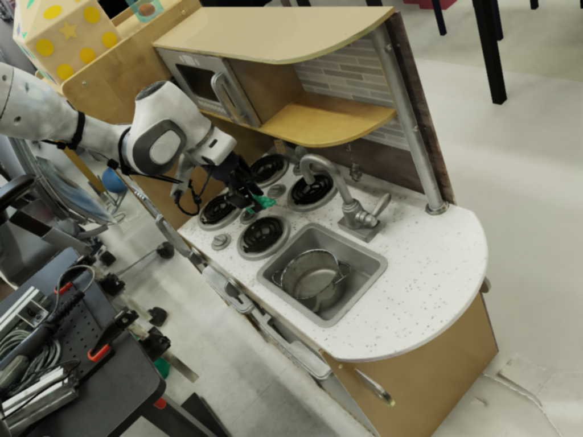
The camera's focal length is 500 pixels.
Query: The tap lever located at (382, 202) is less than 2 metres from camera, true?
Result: yes
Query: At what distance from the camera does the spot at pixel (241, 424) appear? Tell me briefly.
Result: It's 1.51 metres away.
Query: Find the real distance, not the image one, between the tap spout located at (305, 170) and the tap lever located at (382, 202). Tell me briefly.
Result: Roughly 0.17 metres in a straight line.
